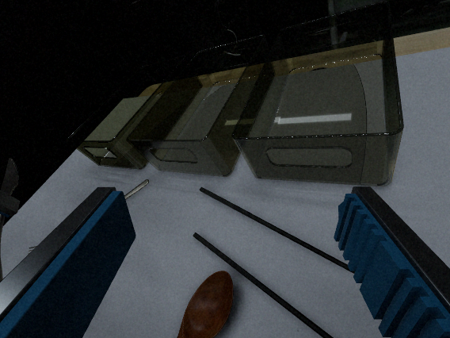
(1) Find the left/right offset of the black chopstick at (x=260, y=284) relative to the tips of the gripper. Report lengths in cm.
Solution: right 2.2 cm
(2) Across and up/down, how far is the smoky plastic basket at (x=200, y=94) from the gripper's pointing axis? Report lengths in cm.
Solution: left 8.0 cm and down 4.2 cm
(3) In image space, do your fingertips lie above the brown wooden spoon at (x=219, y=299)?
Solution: yes
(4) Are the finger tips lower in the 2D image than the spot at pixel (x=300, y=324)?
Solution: no
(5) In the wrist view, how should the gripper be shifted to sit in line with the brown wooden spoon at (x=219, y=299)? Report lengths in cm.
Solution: left 1.6 cm and down 16.1 cm
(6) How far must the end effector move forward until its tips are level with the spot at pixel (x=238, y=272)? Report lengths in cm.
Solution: about 8.5 cm
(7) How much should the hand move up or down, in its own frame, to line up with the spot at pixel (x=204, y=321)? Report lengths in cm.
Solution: down 17.4 cm
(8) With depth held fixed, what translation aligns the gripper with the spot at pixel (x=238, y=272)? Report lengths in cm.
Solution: right 0.1 cm and down 15.1 cm
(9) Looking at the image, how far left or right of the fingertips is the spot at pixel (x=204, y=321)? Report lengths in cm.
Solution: left 3.1 cm
